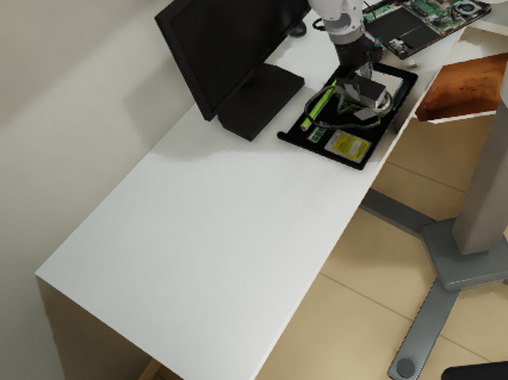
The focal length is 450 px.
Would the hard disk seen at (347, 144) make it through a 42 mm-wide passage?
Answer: Nope.
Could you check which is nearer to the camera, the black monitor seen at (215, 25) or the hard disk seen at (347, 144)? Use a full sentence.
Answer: Measured from the camera, the closer of the black monitor seen at (215, 25) and the hard disk seen at (347, 144) is the black monitor.
